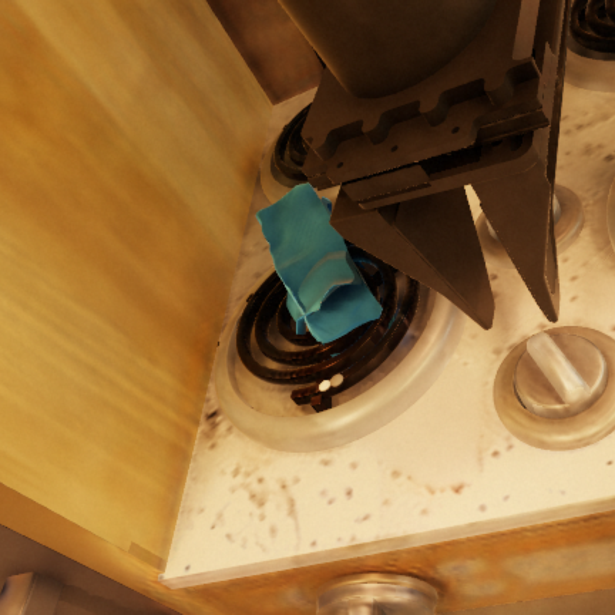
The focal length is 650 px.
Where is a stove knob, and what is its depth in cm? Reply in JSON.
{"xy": [564, 375], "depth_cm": 23.3}
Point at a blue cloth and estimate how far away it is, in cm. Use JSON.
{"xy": [302, 224], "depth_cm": 32.6}
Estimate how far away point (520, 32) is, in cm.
18.0
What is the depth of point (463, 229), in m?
0.250
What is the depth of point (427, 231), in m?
0.230
